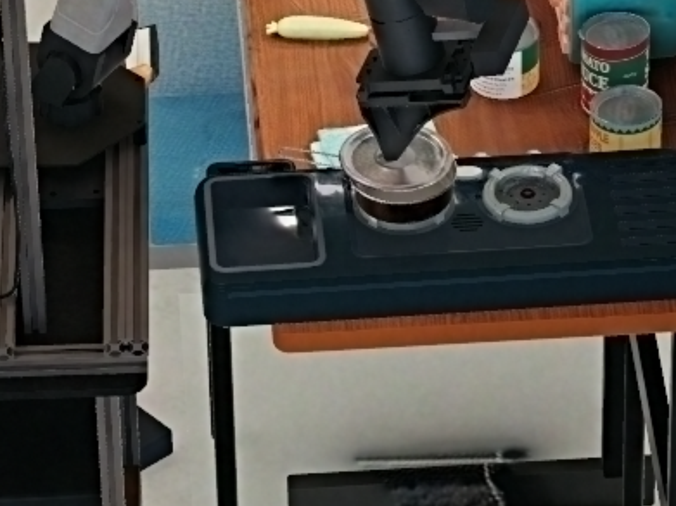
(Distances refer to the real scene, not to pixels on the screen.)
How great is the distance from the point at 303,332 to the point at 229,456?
767 millimetres

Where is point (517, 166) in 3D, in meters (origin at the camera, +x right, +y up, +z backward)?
(0.163, 0.078, -4.569)

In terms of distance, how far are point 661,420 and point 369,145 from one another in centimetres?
48.0

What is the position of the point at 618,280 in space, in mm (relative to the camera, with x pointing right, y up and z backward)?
(248, -24, -4468)

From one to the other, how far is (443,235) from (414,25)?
0.223 metres

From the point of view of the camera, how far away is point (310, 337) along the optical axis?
4.461m

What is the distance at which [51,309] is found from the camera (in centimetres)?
456.1

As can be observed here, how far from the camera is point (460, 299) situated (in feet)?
14.658

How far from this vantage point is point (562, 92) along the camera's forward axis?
473.9 cm

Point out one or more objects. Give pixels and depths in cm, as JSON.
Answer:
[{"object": "utensil", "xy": [313, 31], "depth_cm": 480.4}, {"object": "black stove", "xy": [284, 230], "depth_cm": 456.1}]

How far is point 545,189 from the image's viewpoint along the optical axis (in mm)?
4549

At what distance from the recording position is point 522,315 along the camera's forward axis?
4.474 metres

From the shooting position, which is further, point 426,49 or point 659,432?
point 659,432

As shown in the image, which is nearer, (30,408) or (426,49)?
(426,49)

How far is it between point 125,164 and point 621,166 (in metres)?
0.464

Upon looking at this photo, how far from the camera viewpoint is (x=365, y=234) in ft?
14.783

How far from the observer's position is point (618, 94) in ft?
15.279
